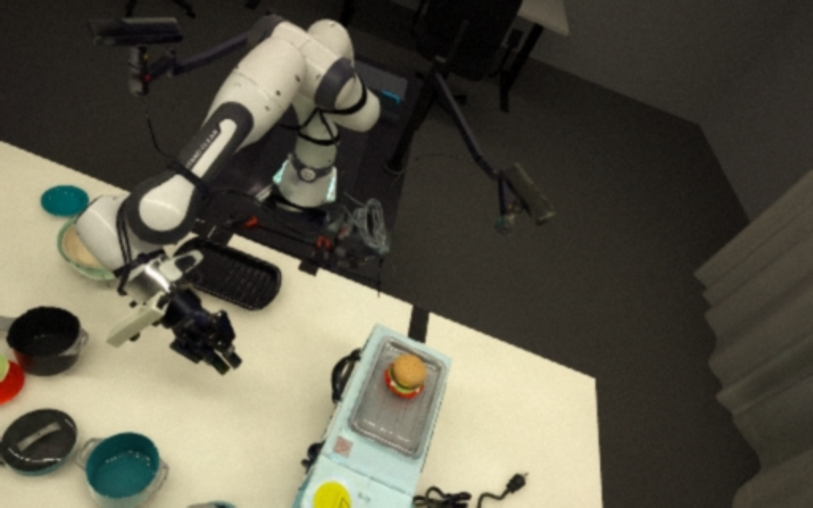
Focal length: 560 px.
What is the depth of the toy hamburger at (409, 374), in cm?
108.0
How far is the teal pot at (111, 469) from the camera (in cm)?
96.7
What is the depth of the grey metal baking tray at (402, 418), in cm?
109.1
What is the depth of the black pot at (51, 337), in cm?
108.8
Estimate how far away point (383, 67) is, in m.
2.39
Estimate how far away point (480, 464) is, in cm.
127.7
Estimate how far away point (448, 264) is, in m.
2.81
